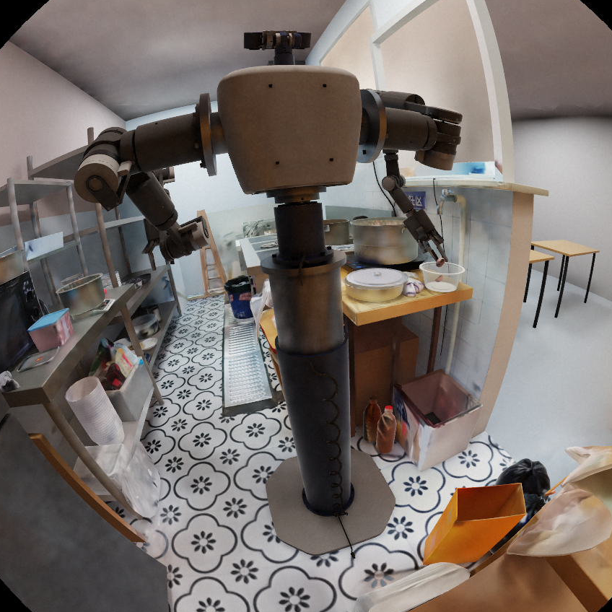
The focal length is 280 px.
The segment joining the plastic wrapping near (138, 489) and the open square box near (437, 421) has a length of 1458 mm.
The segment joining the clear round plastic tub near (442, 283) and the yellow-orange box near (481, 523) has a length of 766 mm.
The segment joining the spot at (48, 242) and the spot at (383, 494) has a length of 1842 mm.
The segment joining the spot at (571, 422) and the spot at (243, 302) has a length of 2786 mm.
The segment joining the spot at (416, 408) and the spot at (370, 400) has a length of 209 mm.
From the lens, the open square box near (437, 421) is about 1254 mm away.
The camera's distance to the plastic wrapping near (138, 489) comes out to 888 mm.
